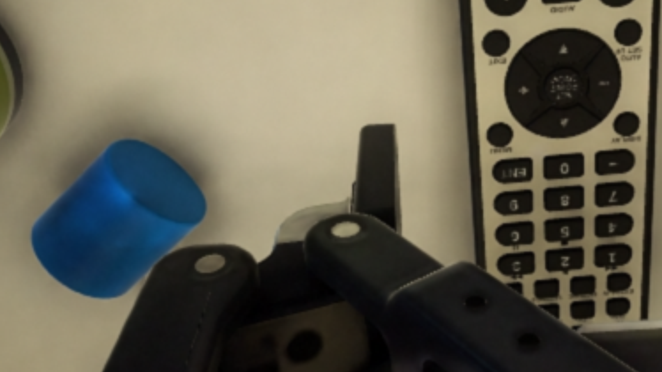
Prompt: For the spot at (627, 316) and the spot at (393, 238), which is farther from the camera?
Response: spot at (627, 316)

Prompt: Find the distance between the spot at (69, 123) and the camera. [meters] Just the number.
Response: 0.242

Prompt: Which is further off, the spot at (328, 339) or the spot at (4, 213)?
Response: spot at (4, 213)

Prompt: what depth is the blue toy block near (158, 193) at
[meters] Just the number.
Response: 0.227

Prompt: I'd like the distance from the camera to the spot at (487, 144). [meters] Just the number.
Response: 0.212

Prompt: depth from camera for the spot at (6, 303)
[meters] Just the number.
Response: 0.273

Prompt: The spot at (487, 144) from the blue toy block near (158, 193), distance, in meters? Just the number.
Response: 0.087

